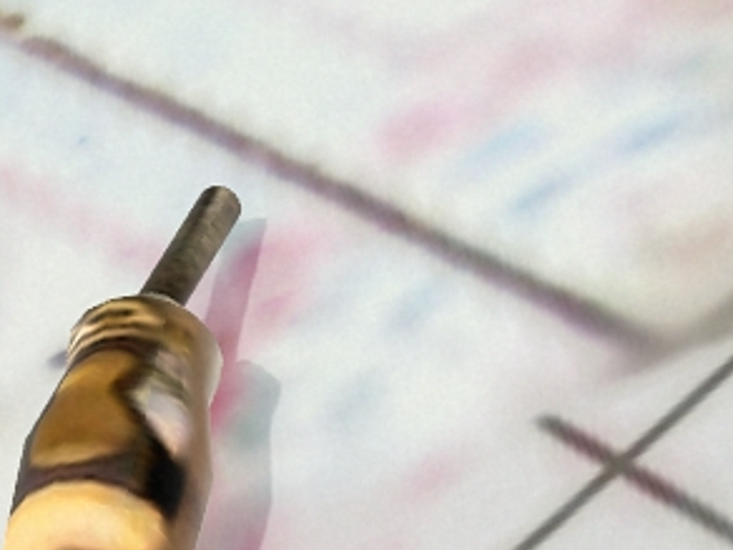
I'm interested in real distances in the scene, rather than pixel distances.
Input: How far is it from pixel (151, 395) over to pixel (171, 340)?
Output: 2 cm
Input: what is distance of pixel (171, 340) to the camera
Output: 95 cm
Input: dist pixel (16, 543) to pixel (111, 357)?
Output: 4 cm
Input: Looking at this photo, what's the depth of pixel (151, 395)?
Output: 94 cm
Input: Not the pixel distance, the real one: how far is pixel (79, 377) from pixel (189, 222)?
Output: 6 cm
